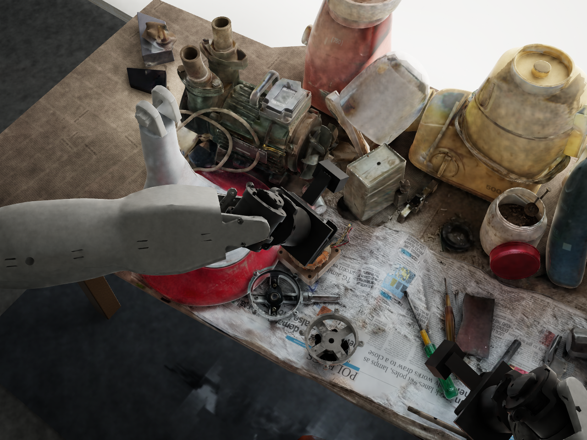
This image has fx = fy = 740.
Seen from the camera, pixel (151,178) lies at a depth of 111.9 centimeters.
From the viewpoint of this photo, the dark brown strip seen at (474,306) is 115.2 centimeters away.
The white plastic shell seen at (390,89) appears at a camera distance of 116.2 centimeters.
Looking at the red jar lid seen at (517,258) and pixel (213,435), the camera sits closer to the red jar lid seen at (517,258).
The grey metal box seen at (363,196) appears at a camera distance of 118.6 centimeters.
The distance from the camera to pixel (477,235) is 122.9 centimeters.
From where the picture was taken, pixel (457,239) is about 122.3 centimeters away.
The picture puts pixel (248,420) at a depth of 181.7 centimeters.
